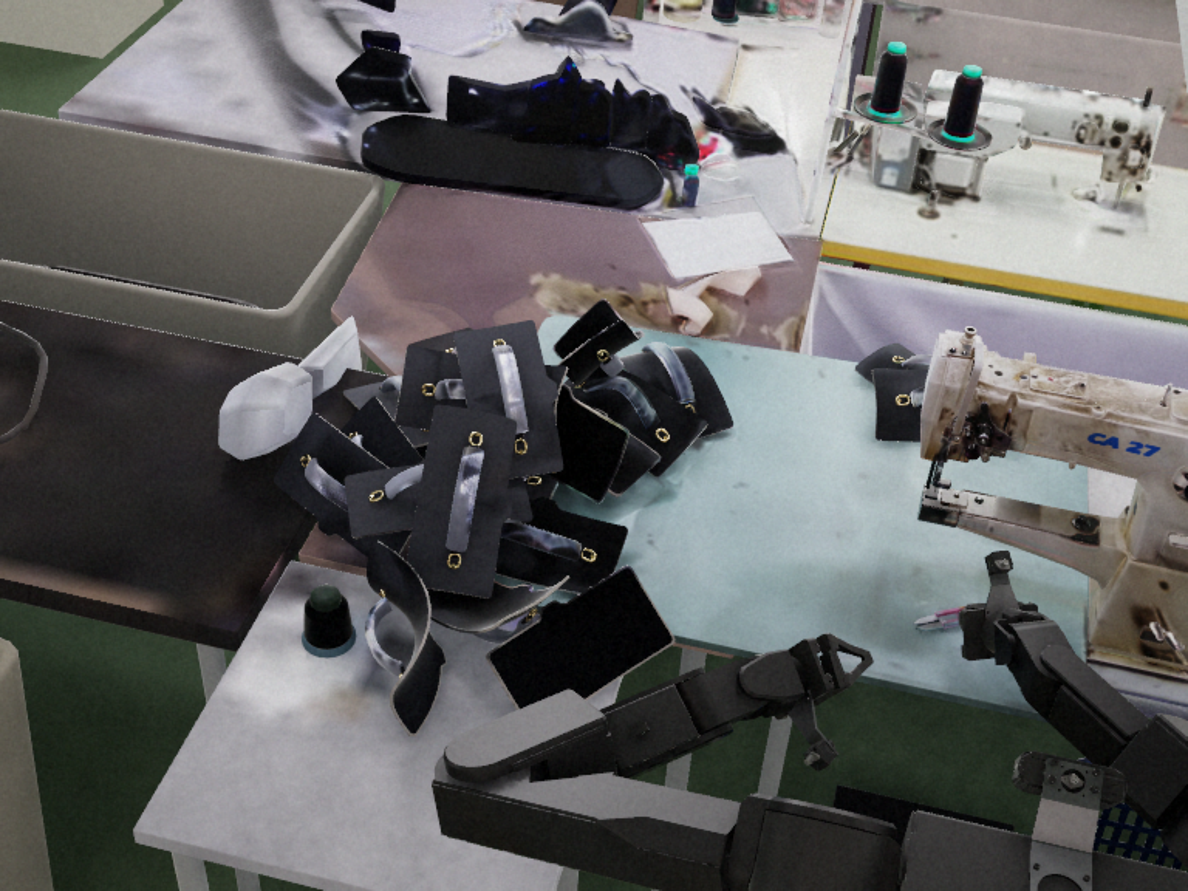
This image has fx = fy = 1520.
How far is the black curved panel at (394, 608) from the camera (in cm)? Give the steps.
Real size ≈ 25.3 cm
Opposite edges: (376, 541), (426, 720)
Size in pixels = √((426 - 376)² + (720 - 541)²) = 186 px
Distance = focal length · real size / size in pixels = 1520 · 25.3 / 186 = 206.8 cm
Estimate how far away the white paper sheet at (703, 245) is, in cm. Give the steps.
Real size ≈ 23.6 cm
Opposite edges: (658, 250), (777, 237)
Size in pixels = √((777 - 658)² + (250 - 237)²) = 120 px
Distance = focal length · real size / size in pixels = 1520 · 23.6 / 120 = 298.9 cm
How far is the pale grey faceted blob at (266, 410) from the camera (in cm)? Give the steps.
Real size ≈ 15.2 cm
Opposite edges: (219, 434), (312, 388)
Size in pixels = √((312 - 219)² + (434 - 388)²) = 104 px
Distance = focal length · real size / size in pixels = 1520 · 15.2 / 104 = 222.2 cm
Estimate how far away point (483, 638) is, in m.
2.035
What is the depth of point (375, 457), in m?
2.243
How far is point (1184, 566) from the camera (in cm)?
200.0
